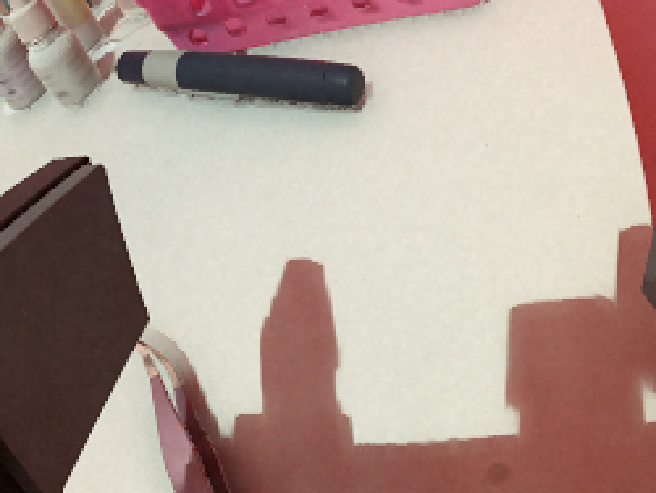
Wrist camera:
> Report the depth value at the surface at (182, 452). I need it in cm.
10.4 cm or so.
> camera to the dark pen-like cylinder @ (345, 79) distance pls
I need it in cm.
The depth is 15.0 cm.
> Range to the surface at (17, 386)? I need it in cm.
Approximately 4.5 cm.
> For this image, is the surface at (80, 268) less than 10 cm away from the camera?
Yes
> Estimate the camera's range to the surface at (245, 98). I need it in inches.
Roughly 7.0 in.
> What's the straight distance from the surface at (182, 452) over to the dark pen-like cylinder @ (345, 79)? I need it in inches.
4.5 in or so.
